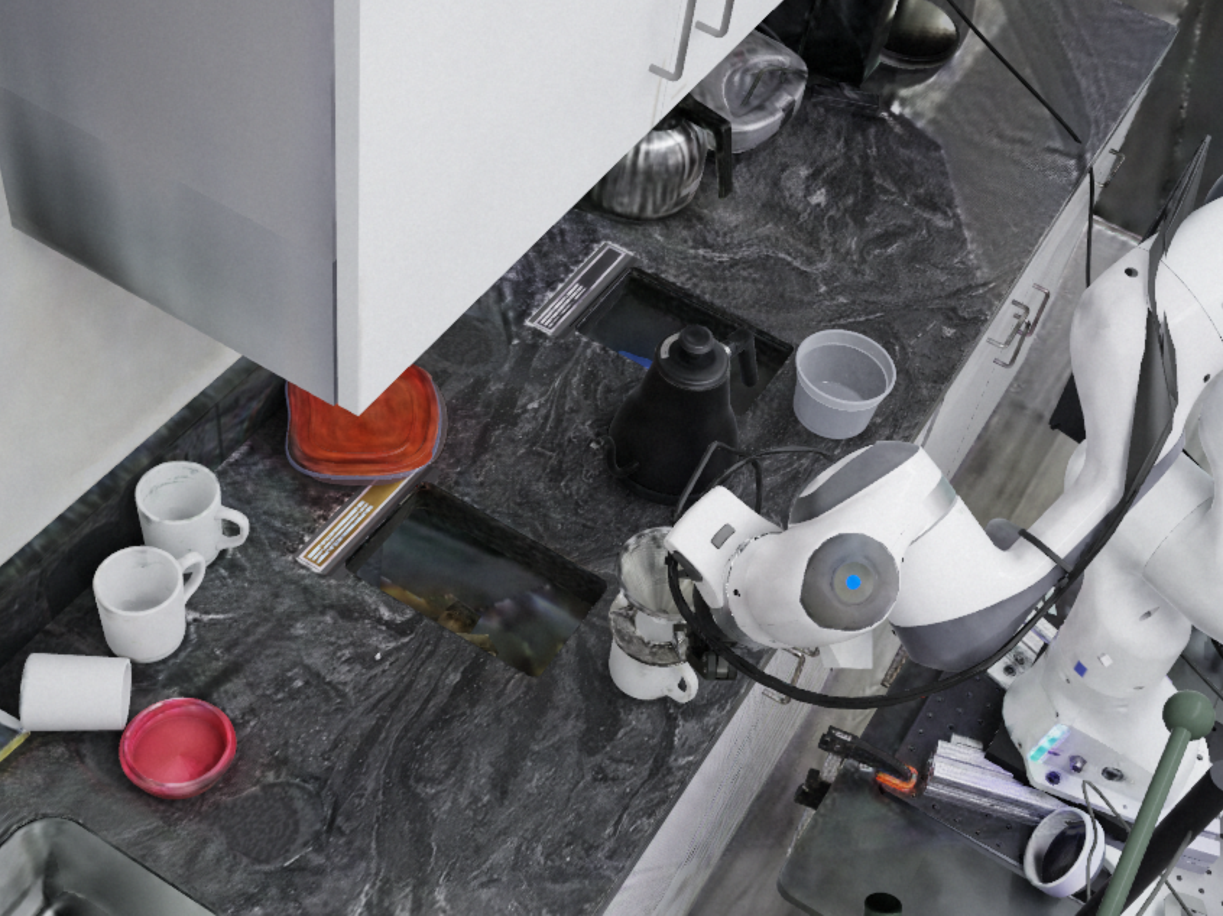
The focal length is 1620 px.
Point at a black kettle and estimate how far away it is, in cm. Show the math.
Pixel: (642, 429)
Opposite edges: (631, 492), (750, 331)
Size in pixels = √((750 − 631)² + (492 − 331)²) = 200 px
Real size ≈ 22.0 cm
Depth = focal length × real size ÷ size in pixels = 1620 × 22.0 ÷ 200 = 178.2 cm
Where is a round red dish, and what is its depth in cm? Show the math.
Pixel: (179, 746)
Opposite edges: (118, 748), (235, 748)
Size in pixels = 235 − 118 = 117 px
Real size ≈ 10.3 cm
Depth = focal length × real size ÷ size in pixels = 1620 × 10.3 ÷ 117 = 142.6 cm
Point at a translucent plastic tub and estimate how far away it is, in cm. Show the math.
Pixel: (829, 382)
Opposite edges: (843, 438), (847, 330)
Size in pixels = √((847 − 843)² + (438 − 330)²) = 108 px
Real size ≈ 12.8 cm
Depth = focal length × real size ÷ size in pixels = 1620 × 12.8 ÷ 108 = 192.0 cm
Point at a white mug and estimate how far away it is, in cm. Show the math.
Pixel: (149, 601)
Opposite edges: (138, 662), (152, 547)
Size in pixels = √((152 − 138)² + (662 − 547)²) = 116 px
Real size ≈ 11.3 cm
Depth = focal length × real size ÷ size in pixels = 1620 × 11.3 ÷ 116 = 157.8 cm
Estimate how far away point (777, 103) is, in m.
2.173
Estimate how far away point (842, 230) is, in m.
2.138
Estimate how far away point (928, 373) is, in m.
1.986
